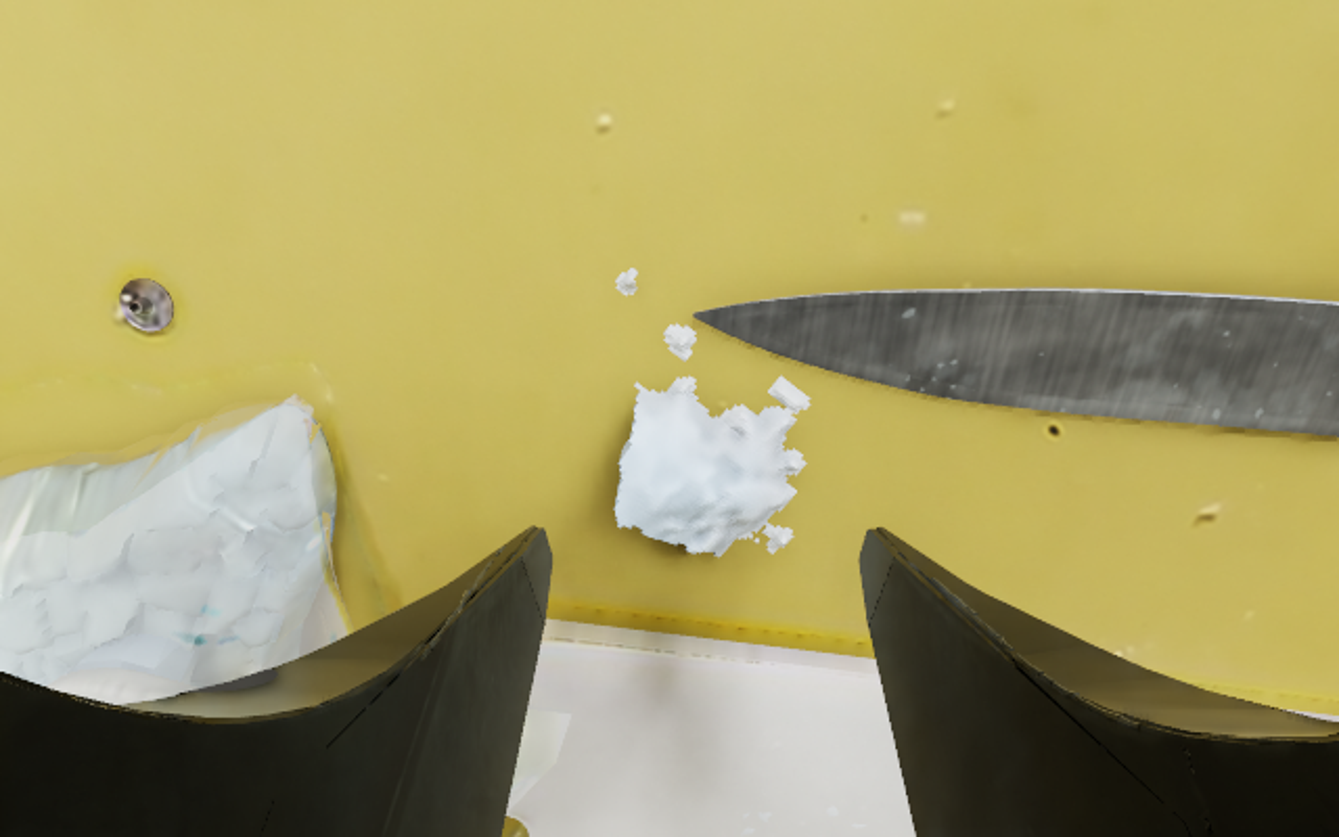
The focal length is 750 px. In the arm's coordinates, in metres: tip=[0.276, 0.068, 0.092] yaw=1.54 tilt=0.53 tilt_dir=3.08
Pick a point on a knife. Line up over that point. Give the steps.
Knife: at (1222, 346)
Where the gripper would land: (700, 454)
Error right in the image ≈ 0.115 m
Error up in the image ≈ 0.025 m
Image right, in the arm's axes = (cos(yaw), sin(yaw)) = (cos(1.54), sin(1.54)) = (0.031, 1.000)
Image up, in the arm's axes = (-sin(yaw), cos(yaw)) = (-1.000, 0.031)
Move = error right × image right + error up × image up = 0.115 × (0.031, 1.000) + 0.025 × (-1.000, 0.031) = (-0.021, 0.116) m
Target = tip + move = (0.276, 0.068) + (-0.021, 0.116) = (0.255, 0.184) m
Length of the move = √((-0.021)² + 0.116²) = 0.118 m
Lined up already (within 0.02 m)? 0.118 ≥ 0.02, so no
